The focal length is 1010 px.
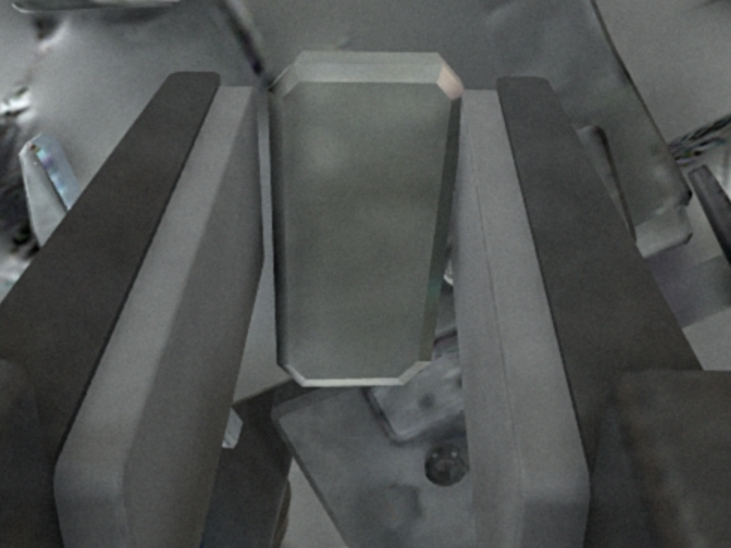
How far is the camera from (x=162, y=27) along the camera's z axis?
23.9cm

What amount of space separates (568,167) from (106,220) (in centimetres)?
3.1

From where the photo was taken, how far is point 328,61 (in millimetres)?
84

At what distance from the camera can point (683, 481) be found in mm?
35

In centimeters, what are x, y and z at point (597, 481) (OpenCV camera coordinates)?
(1.0, 0.9, 4.2)

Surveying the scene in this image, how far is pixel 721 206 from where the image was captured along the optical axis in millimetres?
230

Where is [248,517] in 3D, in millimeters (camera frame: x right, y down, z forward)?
(-35, 73, 307)

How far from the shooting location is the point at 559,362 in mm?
51

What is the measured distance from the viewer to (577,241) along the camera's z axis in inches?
2.39

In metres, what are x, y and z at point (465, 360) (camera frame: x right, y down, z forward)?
(0.007, 0.006, 0.075)

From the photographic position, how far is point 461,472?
31.8 cm

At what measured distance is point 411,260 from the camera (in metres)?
0.09

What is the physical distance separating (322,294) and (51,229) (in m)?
0.17

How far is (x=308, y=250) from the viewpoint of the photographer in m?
0.09
